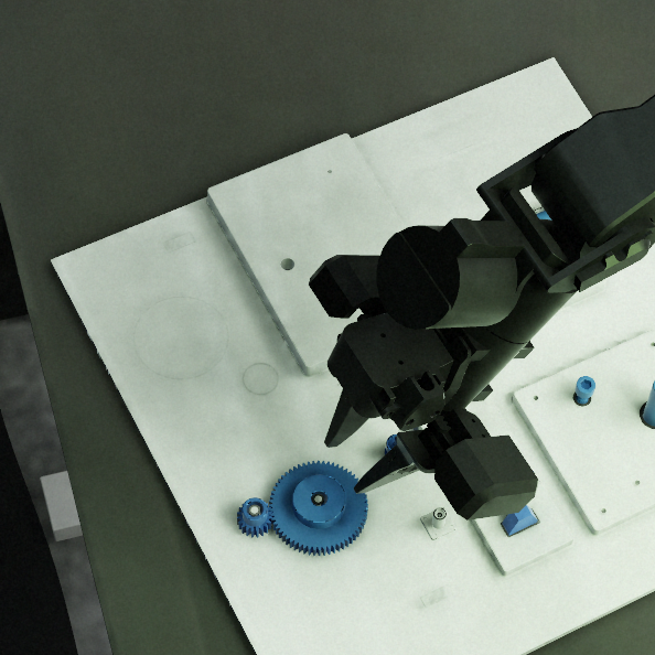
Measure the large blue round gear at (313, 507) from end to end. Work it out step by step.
True span ~ 6.1 cm
Edges: (271, 507), (368, 507)
Apparent span = 368 - 271 = 97 px
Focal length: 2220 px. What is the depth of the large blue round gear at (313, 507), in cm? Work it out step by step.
Depth = focal length * true span / apparent span = 2220 * 6.1 / 97 = 139.6 cm
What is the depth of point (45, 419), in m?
2.300
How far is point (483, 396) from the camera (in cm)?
135.4
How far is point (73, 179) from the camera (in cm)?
151.0
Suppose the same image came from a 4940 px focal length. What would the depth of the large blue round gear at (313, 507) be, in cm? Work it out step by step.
Depth = focal length * true span / apparent span = 4940 * 6.1 / 97 = 310.7 cm
